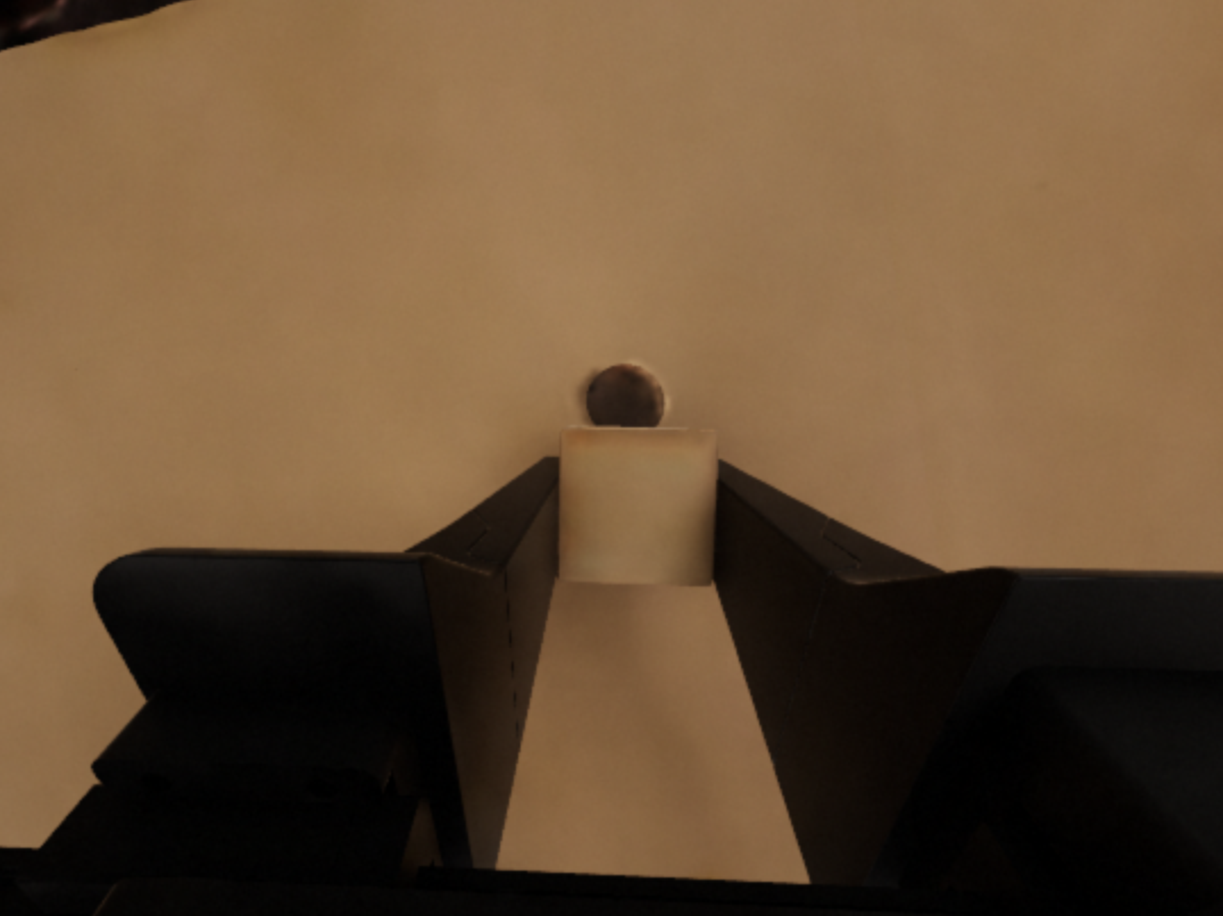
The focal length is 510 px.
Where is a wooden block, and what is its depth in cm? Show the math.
Location: (655, 533)
Opposite edges: (559, 504), (715, 507)
Apparent size = sqrt((715 - 559)**2 + (507 - 504)**2) = 156 px
Real size ~ 3.0 cm
Depth = focal length * real size / apparent size = 510 * 3.0 / 156 = 9.8 cm
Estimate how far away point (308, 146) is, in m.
0.140
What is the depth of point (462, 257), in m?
0.141
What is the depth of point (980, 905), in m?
0.041
